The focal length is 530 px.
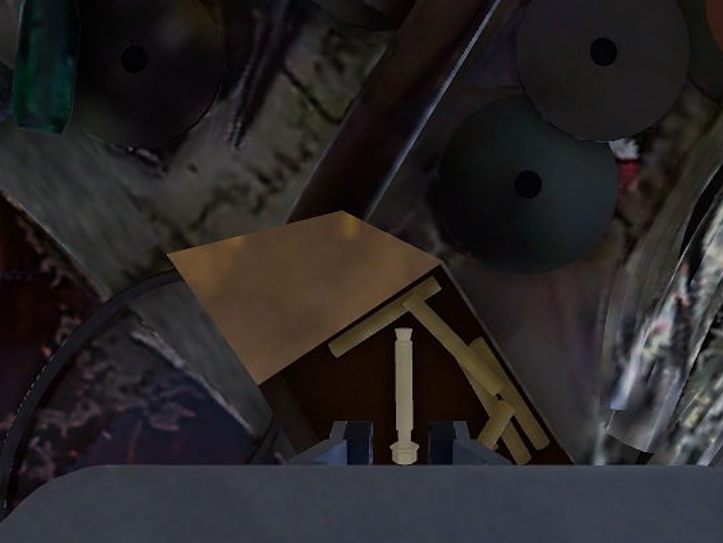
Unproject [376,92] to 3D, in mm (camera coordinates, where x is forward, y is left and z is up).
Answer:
(232, -7, 78)

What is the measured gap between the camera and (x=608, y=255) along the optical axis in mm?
261

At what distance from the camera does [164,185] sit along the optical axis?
10.91 inches

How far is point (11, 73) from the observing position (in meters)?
0.262

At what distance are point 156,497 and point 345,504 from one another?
0.050 meters

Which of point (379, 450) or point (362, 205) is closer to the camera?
point (362, 205)

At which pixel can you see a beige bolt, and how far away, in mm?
[403,390], 253 mm

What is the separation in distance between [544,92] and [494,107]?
0.025m

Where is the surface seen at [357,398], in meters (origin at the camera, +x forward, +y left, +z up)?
(0.264, 0.001, -0.062)

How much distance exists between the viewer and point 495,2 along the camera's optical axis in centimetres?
23.5

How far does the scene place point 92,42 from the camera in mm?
273

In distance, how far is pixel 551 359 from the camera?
26.6 cm

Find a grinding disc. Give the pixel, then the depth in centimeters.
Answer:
(578, 63), 24.9 centimeters

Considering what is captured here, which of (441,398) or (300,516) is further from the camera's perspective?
(441,398)

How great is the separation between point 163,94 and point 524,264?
0.647 feet

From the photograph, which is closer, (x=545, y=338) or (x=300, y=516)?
(x=300, y=516)

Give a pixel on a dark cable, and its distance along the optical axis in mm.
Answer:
(3, 469), 285 mm

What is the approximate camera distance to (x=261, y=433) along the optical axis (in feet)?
0.914

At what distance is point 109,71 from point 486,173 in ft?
0.631

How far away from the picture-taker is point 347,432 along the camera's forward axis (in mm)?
196
